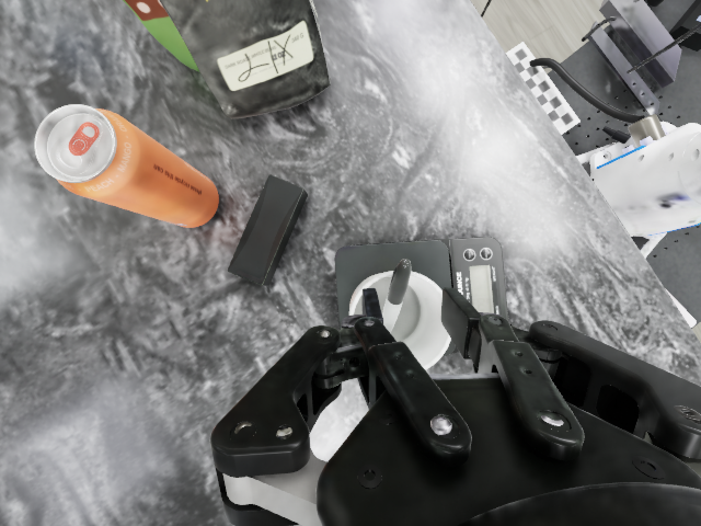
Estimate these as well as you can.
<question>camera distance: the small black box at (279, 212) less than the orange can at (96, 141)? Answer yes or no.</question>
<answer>No.</answer>
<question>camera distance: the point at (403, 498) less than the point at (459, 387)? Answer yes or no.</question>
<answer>Yes.</answer>
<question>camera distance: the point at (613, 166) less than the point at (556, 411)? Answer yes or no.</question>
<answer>No.</answer>
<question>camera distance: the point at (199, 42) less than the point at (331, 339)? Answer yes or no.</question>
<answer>No.</answer>
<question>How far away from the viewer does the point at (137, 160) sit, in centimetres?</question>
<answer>21.6</answer>
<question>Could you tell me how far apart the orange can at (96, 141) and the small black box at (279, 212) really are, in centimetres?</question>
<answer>16.0</answer>
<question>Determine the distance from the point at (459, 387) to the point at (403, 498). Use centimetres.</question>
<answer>3.8</answer>
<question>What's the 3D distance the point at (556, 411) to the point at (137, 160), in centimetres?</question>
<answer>27.4</answer>
